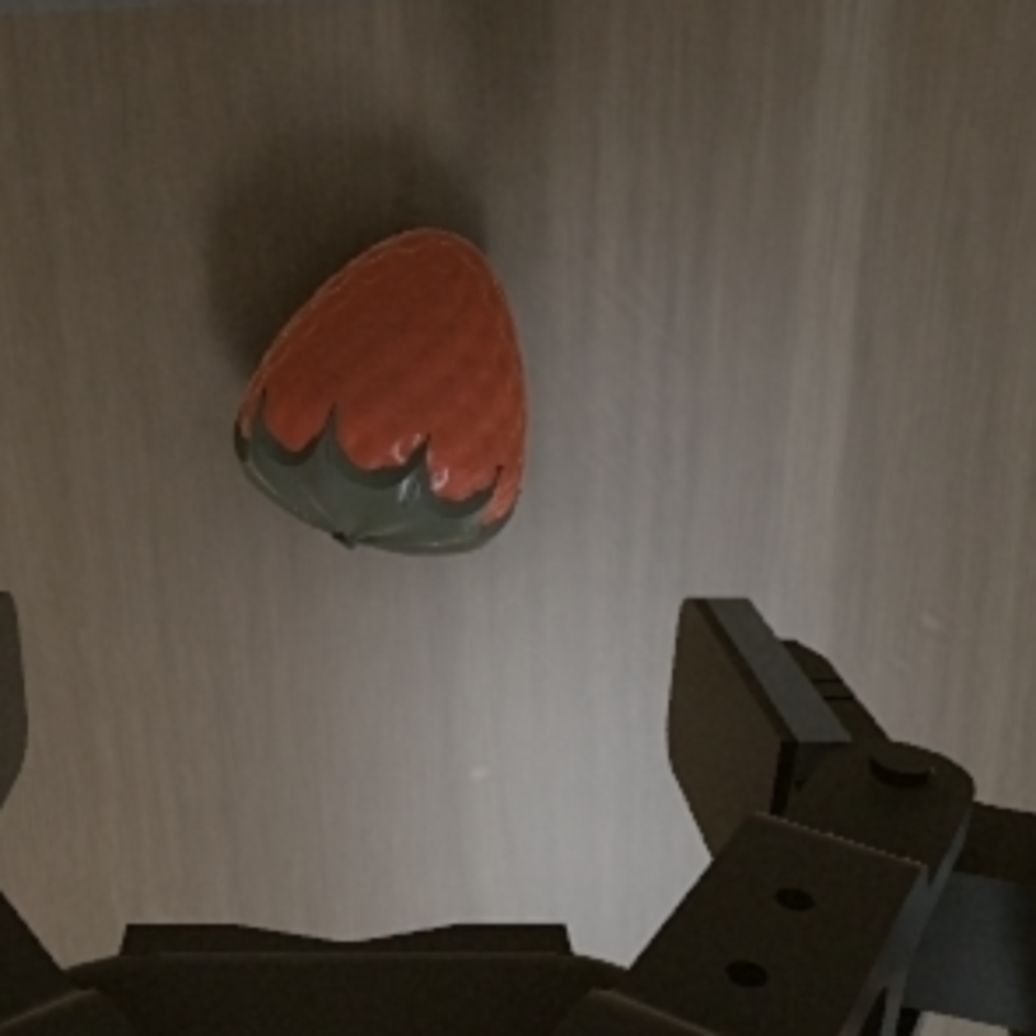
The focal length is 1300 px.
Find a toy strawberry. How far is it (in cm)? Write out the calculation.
Location: (428, 470)
Edges: (381, 245), (381, 549)
Size in pixels = 549 - 245 = 304 px
True size: about 4.5 cm
Distance from the camera = focal length * true size / size in pixels = 1300 * 4.5 / 304 = 19.2 cm
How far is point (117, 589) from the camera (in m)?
0.231
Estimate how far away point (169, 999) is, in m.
0.083
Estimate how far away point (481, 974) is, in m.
0.086
